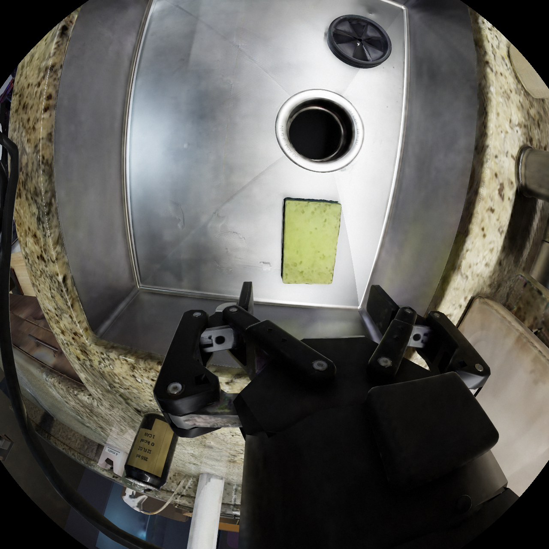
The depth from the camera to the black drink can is 200 millimetres.
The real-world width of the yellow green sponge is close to 73 millimetres.
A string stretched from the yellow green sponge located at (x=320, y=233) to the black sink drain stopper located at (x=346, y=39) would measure 276 millimetres.
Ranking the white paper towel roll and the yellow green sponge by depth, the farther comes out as the white paper towel roll.
